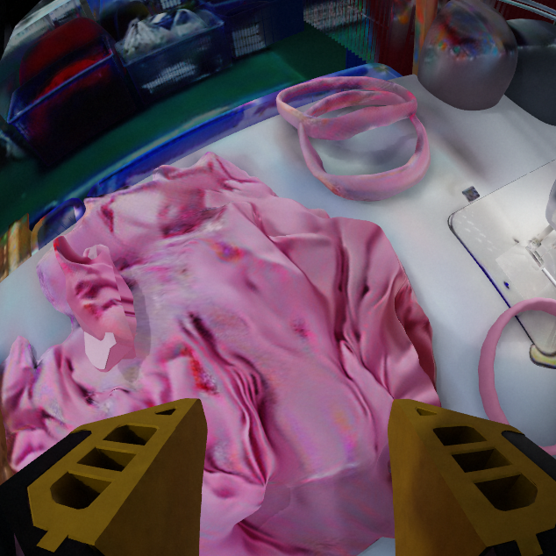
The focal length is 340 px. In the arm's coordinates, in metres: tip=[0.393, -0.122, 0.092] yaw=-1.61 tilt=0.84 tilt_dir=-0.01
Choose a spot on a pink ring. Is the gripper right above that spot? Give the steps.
Pink ring: pixel (362, 124)
Where the gripper would land: (307, 418)
Offset right in the picture ≈ 0.056 m
Offset up in the picture ≈ 0.280 m
Picture right, in the arm's axes = (cos(yaw), sin(yaw)) = (cos(-1.61), sin(-1.61)) = (-0.039, -0.999)
Picture up, in the arm's axes = (-sin(yaw), cos(yaw)) = (0.999, -0.039)
Move = offset right * picture right + offset up * picture up = 0.056 * (-0.039, -0.999) + 0.280 * (0.999, -0.039) = (0.278, -0.067) m
Target = tip + move = (0.393, -0.122) + (0.278, -0.067) = (0.671, -0.189) m
Distance to move = sqrt(0.278^2 + (-0.067)^2) = 0.286 m
Lined up (within 0.02 m)? 0.286 >= 0.02, so no
